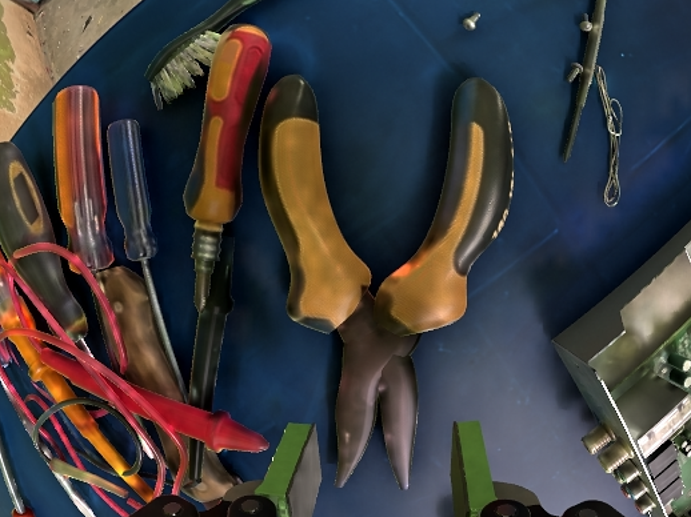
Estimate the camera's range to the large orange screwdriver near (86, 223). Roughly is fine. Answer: The camera is 6 inches from the large orange screwdriver near (86, 223).
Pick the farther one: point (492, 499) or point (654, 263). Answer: I'd go with point (654, 263).
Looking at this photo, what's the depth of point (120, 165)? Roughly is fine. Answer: Estimated at 6 inches.
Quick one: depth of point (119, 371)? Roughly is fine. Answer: Roughly 6 inches from the viewpoint.
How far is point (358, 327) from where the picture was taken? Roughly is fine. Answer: I'd say 6 inches.
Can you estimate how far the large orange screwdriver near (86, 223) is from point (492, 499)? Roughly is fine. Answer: Approximately 7 inches.
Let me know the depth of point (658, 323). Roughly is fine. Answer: Around 5 inches.
